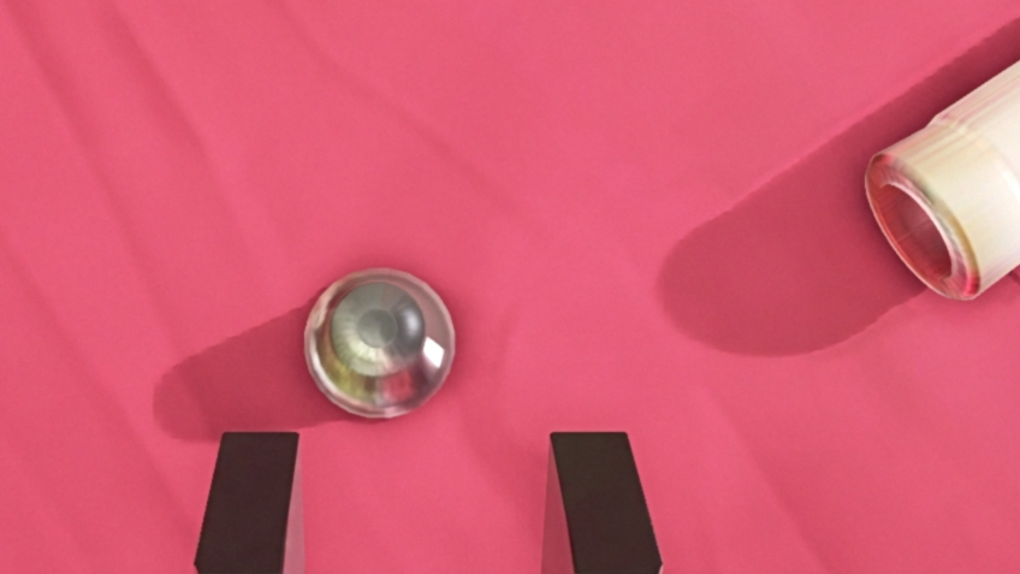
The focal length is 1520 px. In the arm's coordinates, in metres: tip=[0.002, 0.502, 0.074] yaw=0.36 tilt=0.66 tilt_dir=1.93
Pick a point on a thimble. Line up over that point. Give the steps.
Thimble: pixel (351, 349)
Going straight down, the gripper lands at: (417, 514)
Offset right in the picture ~ -0.007 m
Offset up in the picture ~ 0.020 m
Picture right, in the arm's axes = (cos(yaw), sin(yaw)) = (cos(0.36), sin(0.36)) = (0.936, 0.352)
Picture up, in the arm's axes = (-sin(yaw), cos(yaw)) = (-0.352, 0.936)
Move = offset right * picture right + offset up * picture up = -0.007 * (0.936, 0.352) + 0.020 * (-0.352, 0.936) = (-0.014, 0.016) m
Target = tip + move = (0.002, 0.502) + (-0.014, 0.016) = (-0.012, 0.518) m
Length of the move = sqrt((-0.014)**2 + 0.016**2) = 0.021 m
Lined up before the move (within 0.02 m)? 0.021 >= 0.02, so no
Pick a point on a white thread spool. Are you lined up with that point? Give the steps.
White thread spool: pixel (958, 191)
Going straight down, the gripper lands at: (417, 514)
Offset right in the picture ~ 0.064 m
Offset up in the picture ~ 0.038 m
Picture right, in the arm's axes = (cos(yaw), sin(yaw)) = (cos(0.36), sin(0.36)) = (0.936, 0.352)
Picture up, in the arm's axes = (-sin(yaw), cos(yaw)) = (-0.352, 0.936)
Move = offset right * picture right + offset up * picture up = 0.064 * (0.936, 0.352) + 0.038 * (-0.352, 0.936) = (0.047, 0.058) m
Target = tip + move = (0.002, 0.502) + (0.047, 0.058) = (0.049, 0.560) m
Length of the move = sqrt(0.047**2 + 0.058**2) = 0.075 m
Lined up (within 0.02 m)? 0.075 >= 0.02, so no
